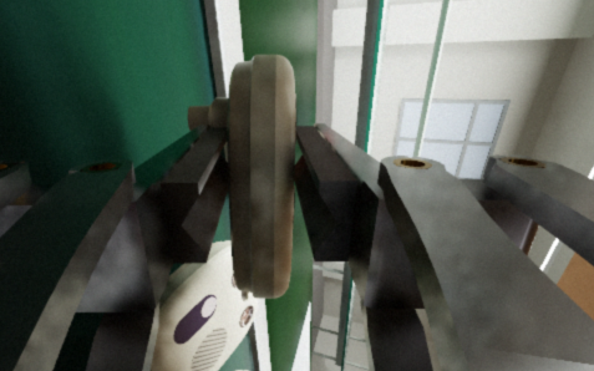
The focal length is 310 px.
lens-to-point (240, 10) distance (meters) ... 0.264
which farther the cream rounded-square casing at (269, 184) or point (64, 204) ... cream rounded-square casing at (269, 184)
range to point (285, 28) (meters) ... 0.376
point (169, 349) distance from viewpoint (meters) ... 0.183
